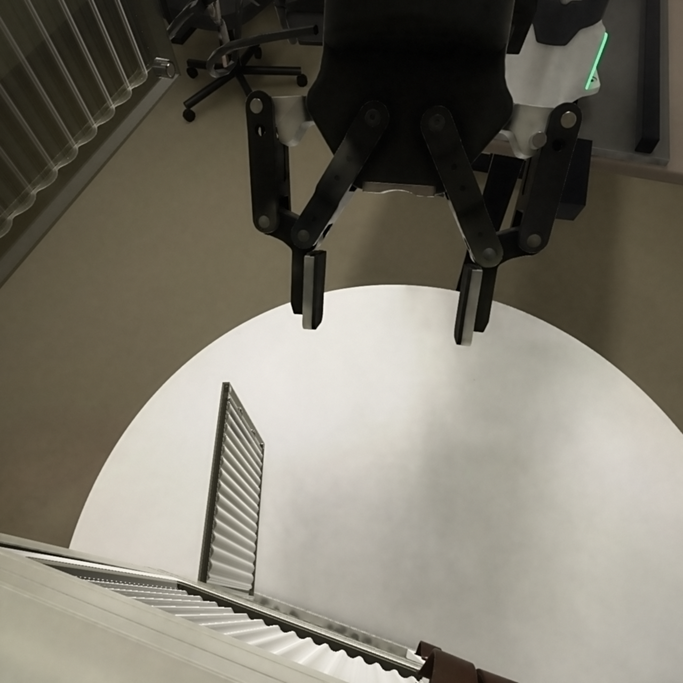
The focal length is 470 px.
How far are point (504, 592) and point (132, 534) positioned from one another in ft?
1.663

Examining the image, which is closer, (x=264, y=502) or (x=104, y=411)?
(x=264, y=502)

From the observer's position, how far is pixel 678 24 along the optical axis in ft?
2.962

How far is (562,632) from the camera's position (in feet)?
1.902

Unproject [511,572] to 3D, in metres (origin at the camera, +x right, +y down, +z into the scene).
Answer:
(0.222, 0.301, 0.615)

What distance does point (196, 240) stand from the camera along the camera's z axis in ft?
6.246

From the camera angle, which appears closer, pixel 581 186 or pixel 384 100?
pixel 384 100

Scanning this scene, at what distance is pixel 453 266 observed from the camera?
1.778 m

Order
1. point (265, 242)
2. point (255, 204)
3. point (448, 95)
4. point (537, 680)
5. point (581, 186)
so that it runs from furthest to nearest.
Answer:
point (265, 242) → point (581, 186) → point (537, 680) → point (255, 204) → point (448, 95)

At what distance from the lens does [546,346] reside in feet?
2.557

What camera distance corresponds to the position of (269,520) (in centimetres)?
66.0

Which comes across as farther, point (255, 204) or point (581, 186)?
point (581, 186)

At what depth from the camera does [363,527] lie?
25.60 inches

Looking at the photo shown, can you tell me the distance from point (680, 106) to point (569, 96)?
0.230 meters

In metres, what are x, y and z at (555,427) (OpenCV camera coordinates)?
(0.322, 0.130, 0.710)

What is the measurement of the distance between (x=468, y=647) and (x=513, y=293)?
1338 millimetres

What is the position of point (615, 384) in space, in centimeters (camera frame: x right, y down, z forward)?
(43.0, 6.8, 74.0)

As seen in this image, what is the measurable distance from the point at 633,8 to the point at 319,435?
3.310ft

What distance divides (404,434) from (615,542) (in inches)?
12.22

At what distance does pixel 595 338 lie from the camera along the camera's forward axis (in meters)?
1.598

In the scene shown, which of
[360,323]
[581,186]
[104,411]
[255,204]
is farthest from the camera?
[104,411]

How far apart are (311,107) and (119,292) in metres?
1.799

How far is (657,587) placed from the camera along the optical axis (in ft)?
1.967
